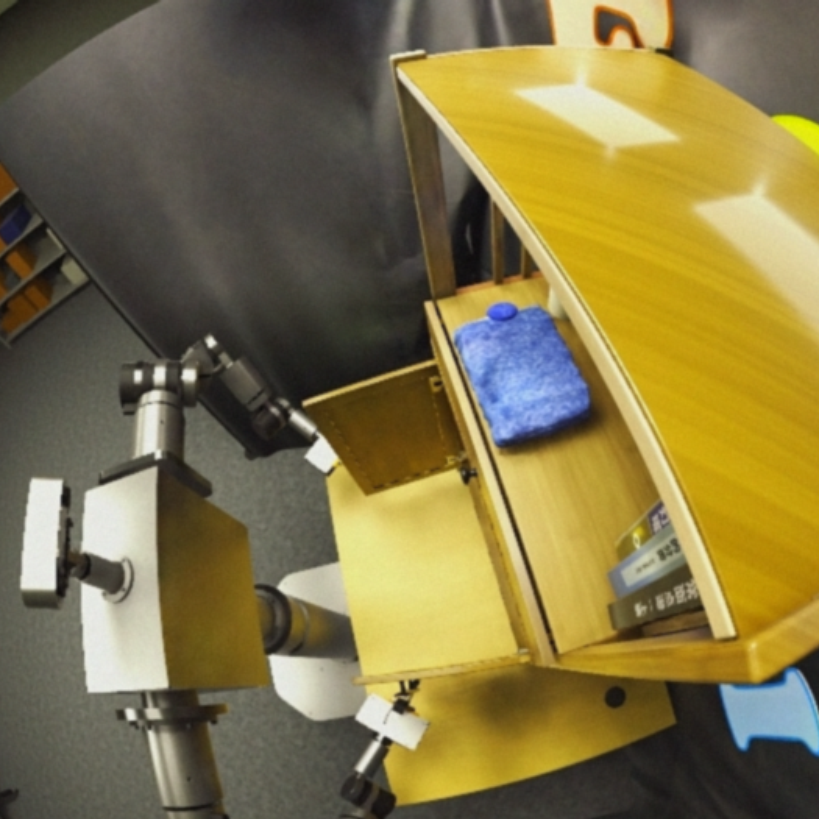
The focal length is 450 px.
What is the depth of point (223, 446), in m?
2.386
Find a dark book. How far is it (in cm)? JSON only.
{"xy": [646, 599], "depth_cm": 34.8}
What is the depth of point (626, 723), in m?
0.973
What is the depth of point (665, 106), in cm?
27.2
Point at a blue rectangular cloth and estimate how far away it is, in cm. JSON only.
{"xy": [538, 397], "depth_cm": 53.7}
